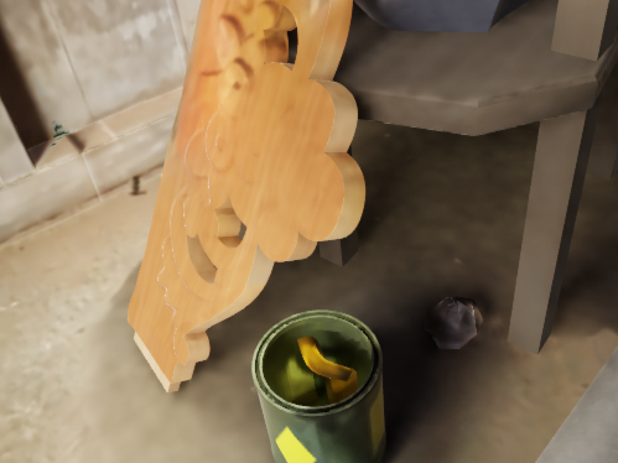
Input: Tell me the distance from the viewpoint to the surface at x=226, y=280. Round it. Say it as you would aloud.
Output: fifty-nine centimetres
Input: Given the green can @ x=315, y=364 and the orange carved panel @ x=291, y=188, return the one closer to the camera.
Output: the orange carved panel
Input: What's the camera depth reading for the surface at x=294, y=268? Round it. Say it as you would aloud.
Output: eighty-five centimetres
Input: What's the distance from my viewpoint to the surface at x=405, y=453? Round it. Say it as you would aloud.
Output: sixty-five centimetres
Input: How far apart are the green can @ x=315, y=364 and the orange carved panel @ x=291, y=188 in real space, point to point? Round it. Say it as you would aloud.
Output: seventeen centimetres
